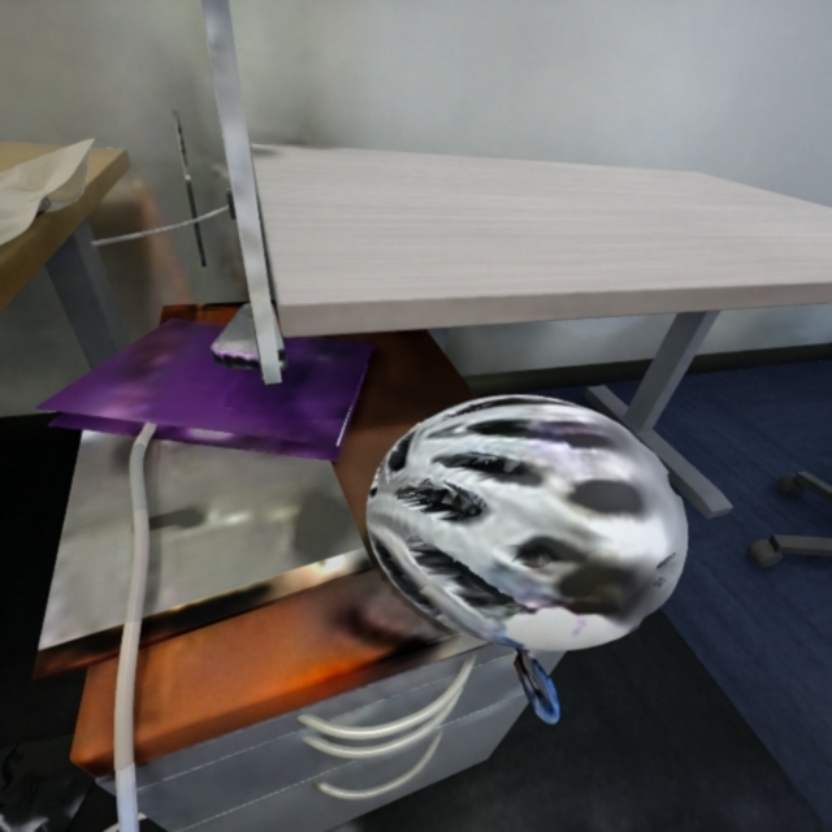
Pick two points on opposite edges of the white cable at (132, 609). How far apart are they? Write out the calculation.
Real span: about 23.6 cm
Edge pixels: (123, 769), (144, 425)
Apparent span = sqrt((144 - 123)^2 + (769 - 425)^2) = 345 px
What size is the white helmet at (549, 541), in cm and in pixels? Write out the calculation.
Real span: about 20.6 cm
Edge pixels: (418, 423), (639, 623)
Apparent span = sqrt((639 - 418)^2 + (623 - 423)^2) = 298 px
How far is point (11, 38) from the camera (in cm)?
70.1
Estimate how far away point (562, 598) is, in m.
0.268
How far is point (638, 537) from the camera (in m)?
0.282
